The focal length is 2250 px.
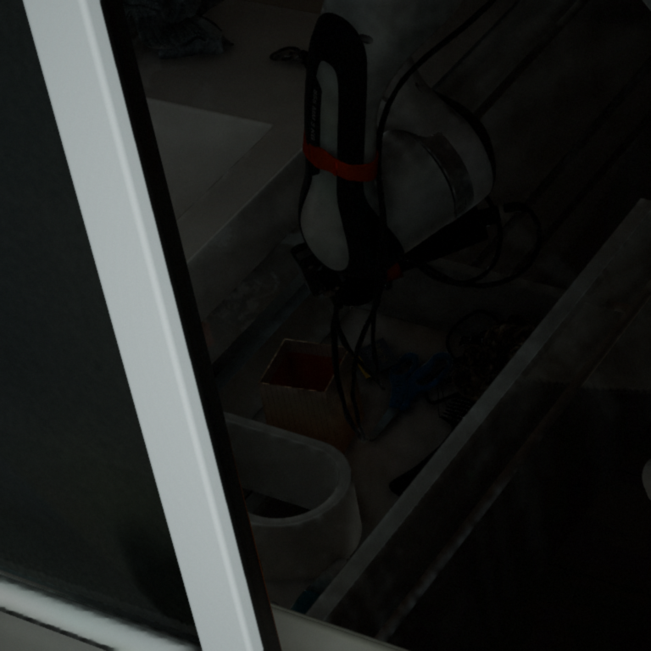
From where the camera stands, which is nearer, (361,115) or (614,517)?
(361,115)

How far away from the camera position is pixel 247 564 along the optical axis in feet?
4.212

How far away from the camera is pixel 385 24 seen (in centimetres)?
174.9

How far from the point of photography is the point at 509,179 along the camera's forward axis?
2.510 meters

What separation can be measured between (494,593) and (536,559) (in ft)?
0.256

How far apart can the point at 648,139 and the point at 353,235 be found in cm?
103.2

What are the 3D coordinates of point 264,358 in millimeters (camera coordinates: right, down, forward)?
(-60, 32, 2234)

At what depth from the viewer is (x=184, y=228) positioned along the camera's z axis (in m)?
2.065

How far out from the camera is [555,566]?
290.0 cm

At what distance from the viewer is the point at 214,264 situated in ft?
6.752

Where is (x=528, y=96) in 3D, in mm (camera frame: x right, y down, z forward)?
(227, -256, 2506)

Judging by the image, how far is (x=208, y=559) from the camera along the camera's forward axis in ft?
4.182

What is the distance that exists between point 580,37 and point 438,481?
88.7cm

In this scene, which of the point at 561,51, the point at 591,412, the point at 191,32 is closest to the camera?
the point at 591,412

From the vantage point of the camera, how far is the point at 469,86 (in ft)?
7.822

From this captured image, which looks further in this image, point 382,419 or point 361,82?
point 382,419

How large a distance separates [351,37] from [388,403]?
22.07 inches

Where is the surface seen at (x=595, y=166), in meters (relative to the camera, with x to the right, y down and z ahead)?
(0.325, -0.191, 2.699)

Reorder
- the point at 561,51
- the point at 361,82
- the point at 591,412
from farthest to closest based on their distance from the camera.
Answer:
the point at 561,51 → the point at 591,412 → the point at 361,82

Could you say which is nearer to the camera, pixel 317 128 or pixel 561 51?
pixel 317 128

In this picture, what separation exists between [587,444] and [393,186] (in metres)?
0.372

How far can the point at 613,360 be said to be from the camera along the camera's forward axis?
210.6cm

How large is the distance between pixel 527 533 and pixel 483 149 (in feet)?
1.186
